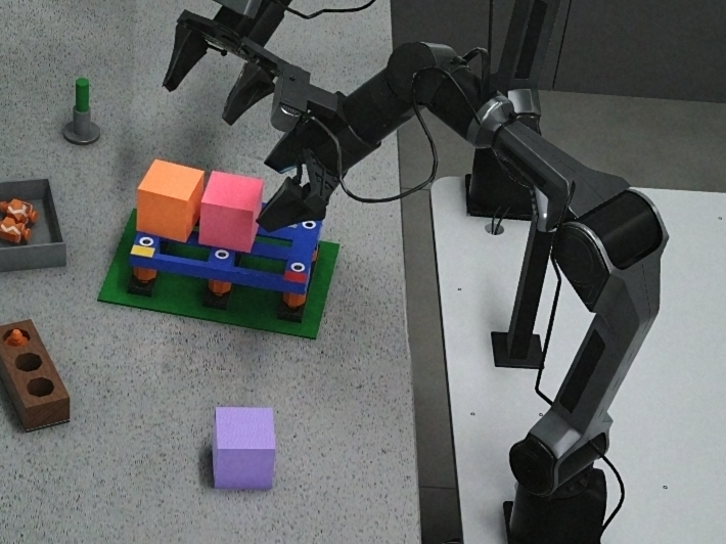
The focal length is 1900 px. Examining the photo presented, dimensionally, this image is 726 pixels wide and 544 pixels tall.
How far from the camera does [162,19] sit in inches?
101.21

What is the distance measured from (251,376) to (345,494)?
7.63 inches

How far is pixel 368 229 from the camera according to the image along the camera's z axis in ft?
7.449

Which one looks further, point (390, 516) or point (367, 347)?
point (367, 347)

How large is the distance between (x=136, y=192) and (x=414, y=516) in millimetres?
592

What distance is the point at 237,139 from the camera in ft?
7.812

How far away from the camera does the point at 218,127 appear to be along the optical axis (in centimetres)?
239.7

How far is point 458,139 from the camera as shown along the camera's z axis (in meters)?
3.868

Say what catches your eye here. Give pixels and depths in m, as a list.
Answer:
- purple block (254, 439): 1.900 m
- pink block (222, 217): 2.090 m
- orange block (181, 190): 2.092 m

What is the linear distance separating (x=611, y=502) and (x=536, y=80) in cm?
55.9

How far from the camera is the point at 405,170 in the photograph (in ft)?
12.372

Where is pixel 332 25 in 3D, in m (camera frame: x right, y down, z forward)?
(-0.041, -0.338, 2.603)

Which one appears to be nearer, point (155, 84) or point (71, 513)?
point (71, 513)

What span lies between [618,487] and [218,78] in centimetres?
77.2

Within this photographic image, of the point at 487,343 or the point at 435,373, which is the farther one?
the point at 435,373

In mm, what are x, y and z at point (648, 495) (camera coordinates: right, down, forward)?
(319, 249, 2118)

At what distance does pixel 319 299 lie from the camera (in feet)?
7.079

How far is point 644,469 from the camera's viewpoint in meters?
2.148
